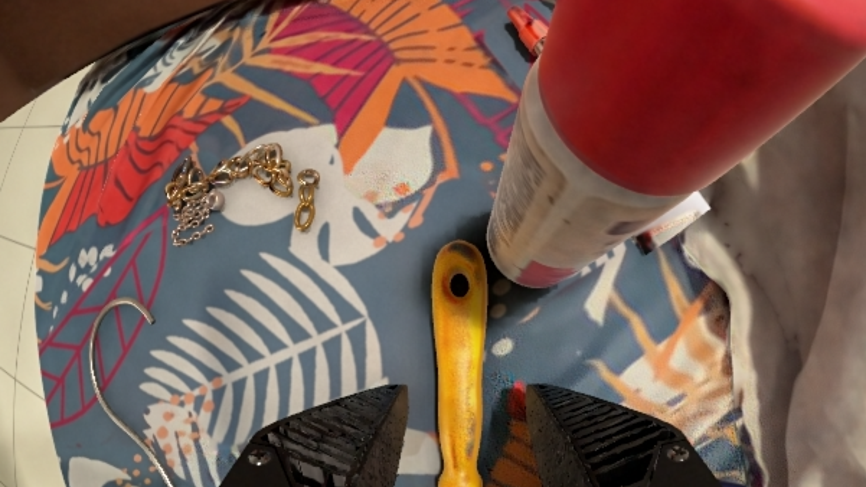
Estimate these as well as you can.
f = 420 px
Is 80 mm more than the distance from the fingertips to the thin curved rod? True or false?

False

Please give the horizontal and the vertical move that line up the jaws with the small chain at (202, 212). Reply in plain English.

For a straight-on approach to the small chain at (202, 212), shift the end effector 114 mm to the left and 54 mm up.

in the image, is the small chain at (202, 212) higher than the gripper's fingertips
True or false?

True.

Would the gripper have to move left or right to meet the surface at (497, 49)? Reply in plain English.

For alignment with the surface at (497, 49), the direction of travel is right.

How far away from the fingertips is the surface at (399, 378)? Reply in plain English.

The surface at (399, 378) is located 31 mm from the end effector's fingertips.

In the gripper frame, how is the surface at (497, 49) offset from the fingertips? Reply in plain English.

Using the gripper's own axes, the move from the fingertips to the surface at (497, 49) is 15 mm to the right, 126 mm up and 77 mm forward.

